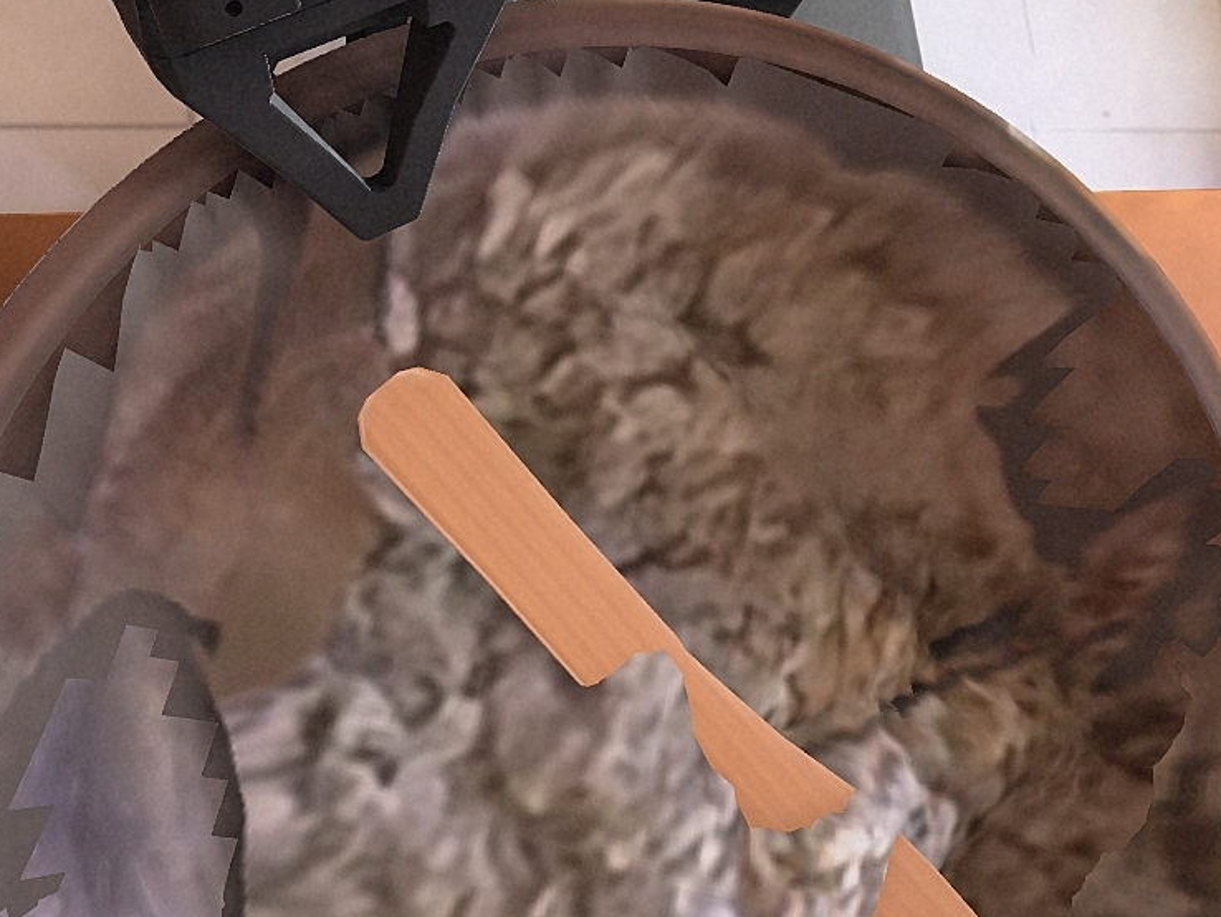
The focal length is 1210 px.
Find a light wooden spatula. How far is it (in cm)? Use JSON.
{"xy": [445, 477], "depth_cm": 28.0}
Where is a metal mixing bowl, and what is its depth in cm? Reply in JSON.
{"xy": [1145, 401], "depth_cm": 30.9}
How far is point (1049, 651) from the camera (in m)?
0.335
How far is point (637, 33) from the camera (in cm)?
27.1
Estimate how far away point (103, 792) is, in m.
0.269
